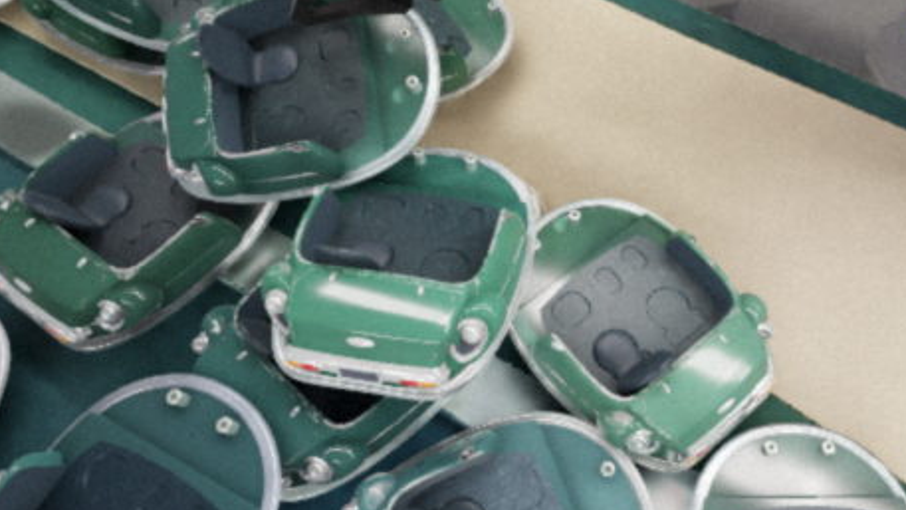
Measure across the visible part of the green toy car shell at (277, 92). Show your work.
Actual size ≈ 18.1 cm
Edges: (160, 102), (439, 80)
Size in the image = √((439 - 160)² + (102 - 80)²) = 280 px
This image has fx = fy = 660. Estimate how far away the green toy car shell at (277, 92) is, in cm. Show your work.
Distance from the camera = focal length × actual size / size in the image = 660 × 18.1 / 280 = 42.7 cm
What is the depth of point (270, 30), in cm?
46.0
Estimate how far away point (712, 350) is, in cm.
40.5
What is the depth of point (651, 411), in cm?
39.1
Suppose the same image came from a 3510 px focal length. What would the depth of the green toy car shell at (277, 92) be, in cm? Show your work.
Distance from the camera = focal length × actual size / size in the image = 3510 × 18.1 / 280 = 226.9 cm
